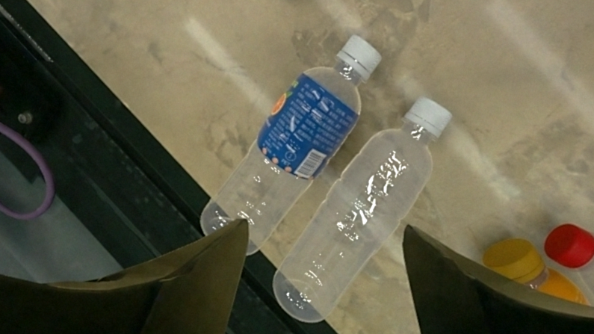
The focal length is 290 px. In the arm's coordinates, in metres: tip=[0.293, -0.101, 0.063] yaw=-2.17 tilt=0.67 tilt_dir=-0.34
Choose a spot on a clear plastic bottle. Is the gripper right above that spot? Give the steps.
Clear plastic bottle: pixel (379, 198)
Going straight down, the gripper lands at: (349, 184)
Gap right in the image ≈ 0.023 m
Gap up in the image ≈ -0.007 m
Image right, in the arm's axes = (cos(yaw), sin(yaw)) = (cos(-2.17), sin(-2.17)) = (-0.564, -0.826)
Image up, in the arm's axes = (-sin(yaw), cos(yaw)) = (0.826, -0.564)
Move = gap right · image right + gap up · image up = 0.023 · (-0.564, -0.826) + (-0.007) · (0.826, -0.564) = (-0.019, -0.015) m
Goal = tip + move = (0.293, -0.101) + (-0.019, -0.015) = (0.274, -0.116) m
Length of the move = √((-0.019)² + (-0.015)²) = 0.024 m
Lined up (within 0.02 m)? 0.024 ≥ 0.02, so no
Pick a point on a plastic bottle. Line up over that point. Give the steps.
Plastic bottle: pixel (333, 94)
Going straight down, the gripper lands at: (349, 184)
Gap right in the image ≈ -0.015 m
Gap up in the image ≈ 0.067 m
Image right, in the arm's axes = (cos(yaw), sin(yaw)) = (cos(-2.17), sin(-2.17)) = (-0.564, -0.826)
Image up, in the arm's axes = (-sin(yaw), cos(yaw)) = (0.826, -0.564)
Move = gap right · image right + gap up · image up = -0.015 · (-0.564, -0.826) + 0.067 · (0.826, -0.564) = (0.064, -0.025) m
Goal = tip + move = (0.293, -0.101) + (0.064, -0.025) = (0.357, -0.126) m
Length of the move = √(0.064² + (-0.025)²) = 0.069 m
Lined up to begin with (within 0.02 m)? 0.069 ≥ 0.02, so no
